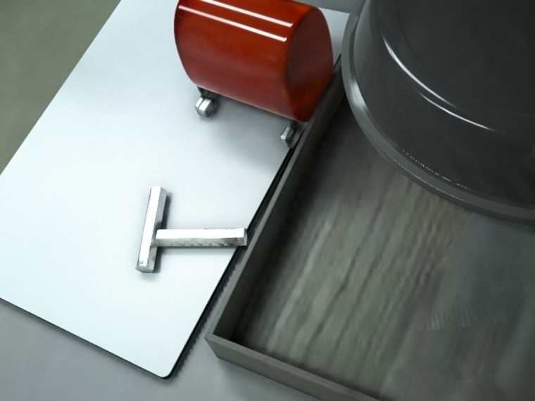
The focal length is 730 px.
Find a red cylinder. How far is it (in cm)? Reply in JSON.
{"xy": [269, 53], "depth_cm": 43.7}
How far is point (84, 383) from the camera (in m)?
0.46
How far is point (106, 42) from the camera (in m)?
0.60
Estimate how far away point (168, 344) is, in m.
0.45
